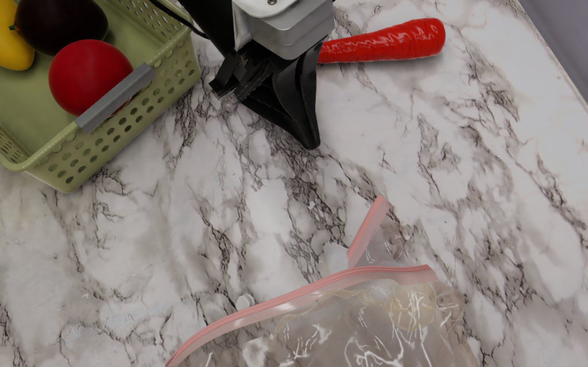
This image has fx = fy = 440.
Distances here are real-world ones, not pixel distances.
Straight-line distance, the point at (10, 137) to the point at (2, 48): 9.5 cm.
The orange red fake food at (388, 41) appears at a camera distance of 46.3 cm.
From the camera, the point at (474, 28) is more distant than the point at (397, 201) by 7.5 cm.
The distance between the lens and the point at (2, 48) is 46.7 cm.
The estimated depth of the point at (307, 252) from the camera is 41.3 cm.
